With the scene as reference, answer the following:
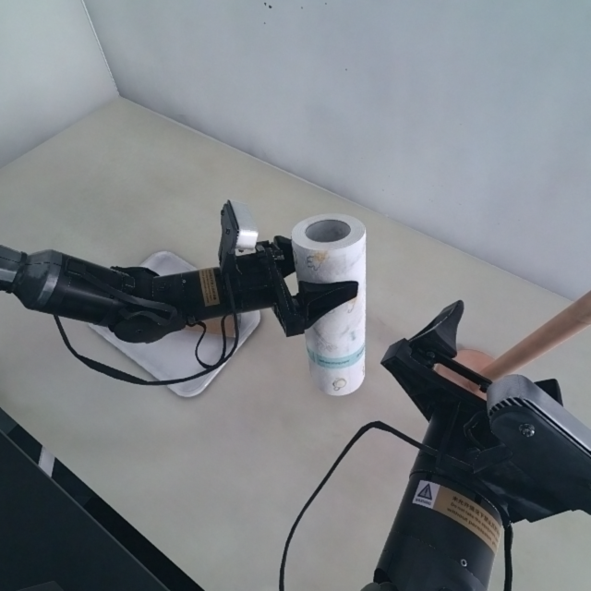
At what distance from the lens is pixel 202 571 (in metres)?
0.455

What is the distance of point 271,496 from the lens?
50.0 centimetres

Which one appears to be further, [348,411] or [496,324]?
[496,324]

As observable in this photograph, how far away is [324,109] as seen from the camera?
2.226ft

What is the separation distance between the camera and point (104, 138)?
90.9 centimetres

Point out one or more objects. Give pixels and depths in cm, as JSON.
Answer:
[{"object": "white paper towel roll", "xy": [331, 235], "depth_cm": 42.1}]

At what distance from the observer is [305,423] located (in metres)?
0.552

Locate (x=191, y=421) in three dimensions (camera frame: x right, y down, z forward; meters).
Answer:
(-0.159, 0.193, 0.550)

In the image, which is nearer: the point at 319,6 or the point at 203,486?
the point at 203,486

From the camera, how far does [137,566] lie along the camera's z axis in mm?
432

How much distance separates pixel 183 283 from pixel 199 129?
0.701 meters

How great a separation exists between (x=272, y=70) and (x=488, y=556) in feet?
2.498

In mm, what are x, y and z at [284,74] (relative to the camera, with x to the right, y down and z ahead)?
(-20, -414, 672)

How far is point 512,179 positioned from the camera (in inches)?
22.84

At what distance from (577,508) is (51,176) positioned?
1.034m

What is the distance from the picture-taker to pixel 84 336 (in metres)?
0.621

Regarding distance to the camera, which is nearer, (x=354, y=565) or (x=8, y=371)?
(x=354, y=565)

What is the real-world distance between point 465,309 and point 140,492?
60.9 centimetres
